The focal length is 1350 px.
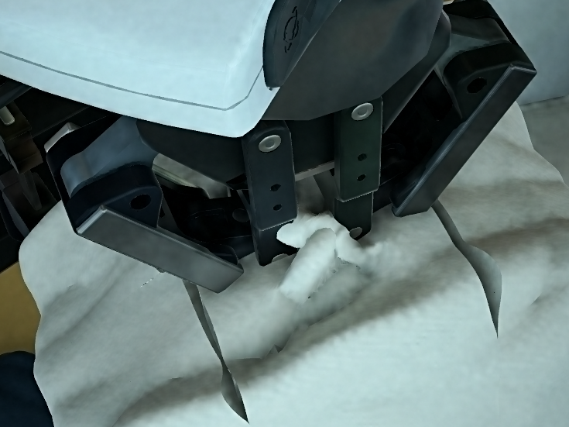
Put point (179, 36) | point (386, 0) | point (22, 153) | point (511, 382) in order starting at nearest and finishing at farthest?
point (179, 36), point (386, 0), point (511, 382), point (22, 153)

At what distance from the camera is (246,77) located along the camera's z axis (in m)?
0.22

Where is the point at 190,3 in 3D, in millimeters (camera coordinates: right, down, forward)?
(-15, -34, 218)

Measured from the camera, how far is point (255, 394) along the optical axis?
359 mm

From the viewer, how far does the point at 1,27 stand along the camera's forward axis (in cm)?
22.5

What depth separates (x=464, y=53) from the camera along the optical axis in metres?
0.36

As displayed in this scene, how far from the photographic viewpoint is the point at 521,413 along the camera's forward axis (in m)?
0.38

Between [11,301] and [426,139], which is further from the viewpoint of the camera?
[11,301]

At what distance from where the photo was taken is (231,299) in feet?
1.24

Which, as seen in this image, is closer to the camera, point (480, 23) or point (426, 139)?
point (480, 23)

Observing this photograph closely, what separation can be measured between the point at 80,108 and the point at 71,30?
20.76 inches

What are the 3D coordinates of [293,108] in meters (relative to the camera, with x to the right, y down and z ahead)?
(0.002, -0.023, 0.301)

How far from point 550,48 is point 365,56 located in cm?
43.6

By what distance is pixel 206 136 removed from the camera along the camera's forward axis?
1.099 feet

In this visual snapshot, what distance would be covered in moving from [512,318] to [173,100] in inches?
7.17

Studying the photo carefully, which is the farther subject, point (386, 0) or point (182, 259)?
point (182, 259)

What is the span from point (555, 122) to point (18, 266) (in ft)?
0.98

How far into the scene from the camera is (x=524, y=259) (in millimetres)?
381

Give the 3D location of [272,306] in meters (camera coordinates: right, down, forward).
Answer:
(-0.003, 0.026, 0.376)

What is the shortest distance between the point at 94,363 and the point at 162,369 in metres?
0.03

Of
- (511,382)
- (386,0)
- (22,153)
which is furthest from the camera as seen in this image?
(22,153)

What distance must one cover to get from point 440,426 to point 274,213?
7.7 centimetres

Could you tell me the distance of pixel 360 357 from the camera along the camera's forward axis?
0.36 meters
